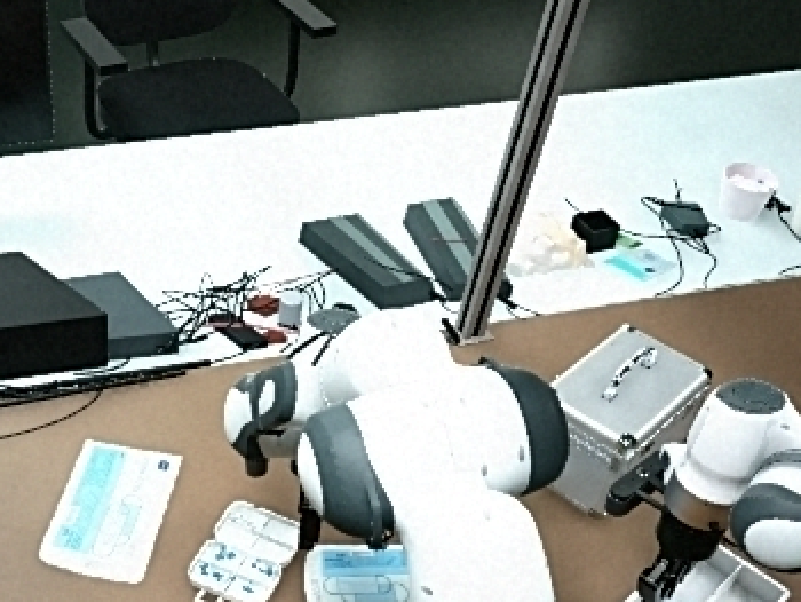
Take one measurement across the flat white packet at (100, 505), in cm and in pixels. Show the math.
Actual size ≈ 14.9 cm
Edge pixels: (64, 493), (160, 525)
Size in pixels = √((160 − 64)² + (525 − 493)²) = 101 px
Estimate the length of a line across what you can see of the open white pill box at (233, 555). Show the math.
Actual size ≈ 11.5 cm
Edge pixels: (208, 540), (278, 581)
Size in pixels = √((278 − 208)² + (581 − 540)²) = 81 px
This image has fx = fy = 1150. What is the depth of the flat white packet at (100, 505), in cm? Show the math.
Distance from the camera = focal length × actual size ÷ size in pixels = 1150 × 14.9 ÷ 101 = 169.7 cm
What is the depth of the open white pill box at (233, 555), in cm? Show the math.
Distance from the camera = focal length × actual size ÷ size in pixels = 1150 × 11.5 ÷ 81 = 163.3 cm
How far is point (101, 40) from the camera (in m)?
2.789
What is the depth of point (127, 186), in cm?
228.1
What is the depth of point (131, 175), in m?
2.313
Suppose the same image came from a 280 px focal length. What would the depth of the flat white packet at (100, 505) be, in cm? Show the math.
Distance from the camera = focal length × actual size ÷ size in pixels = 280 × 14.9 ÷ 101 = 41.3 cm
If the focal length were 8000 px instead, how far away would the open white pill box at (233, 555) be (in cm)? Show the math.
Distance from the camera = focal length × actual size ÷ size in pixels = 8000 × 11.5 ÷ 81 = 1135.8 cm
